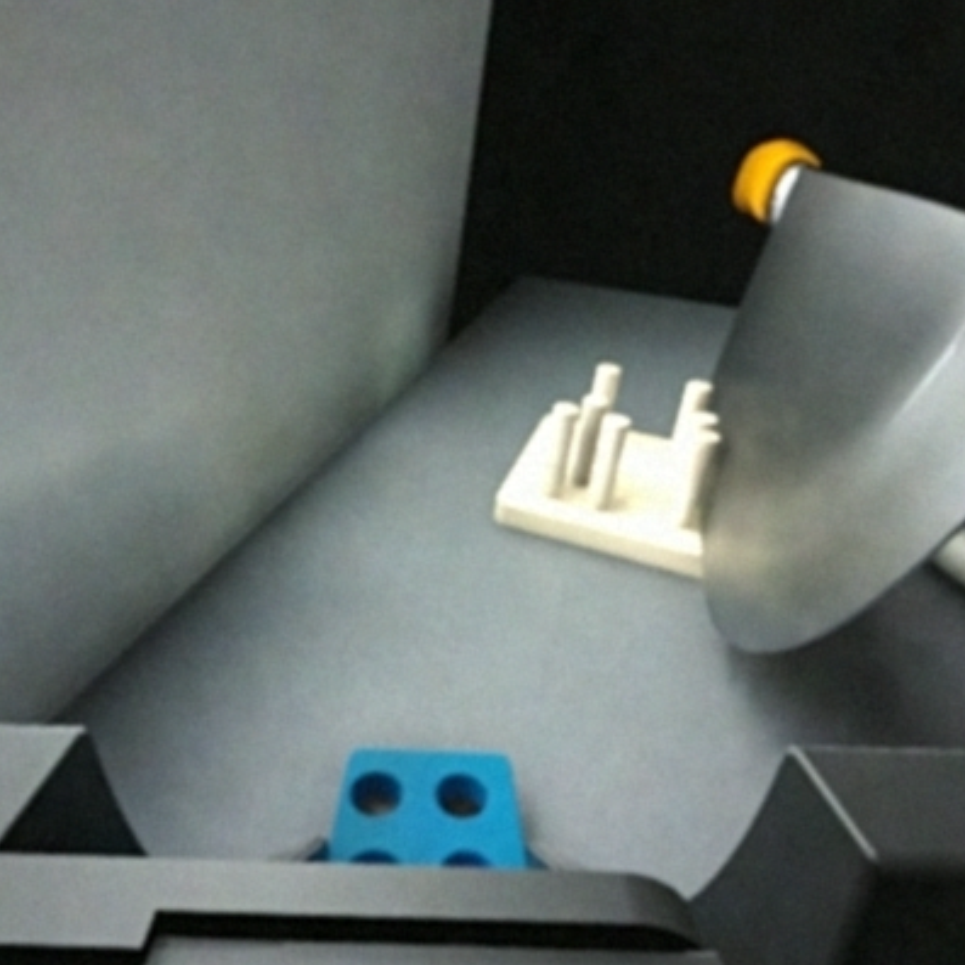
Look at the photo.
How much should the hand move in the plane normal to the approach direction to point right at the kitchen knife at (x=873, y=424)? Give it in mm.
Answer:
86 mm to the right; 88 mm up
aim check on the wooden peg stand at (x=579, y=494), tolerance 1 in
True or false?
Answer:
false
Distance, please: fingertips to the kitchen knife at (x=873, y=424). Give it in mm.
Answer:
about 126 mm
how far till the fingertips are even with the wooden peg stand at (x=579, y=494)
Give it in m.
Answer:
about 0.168 m
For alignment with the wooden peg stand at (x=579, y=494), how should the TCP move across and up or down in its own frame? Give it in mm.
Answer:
63 mm to the right; 12 mm up
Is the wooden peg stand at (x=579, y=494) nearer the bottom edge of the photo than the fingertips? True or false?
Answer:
false
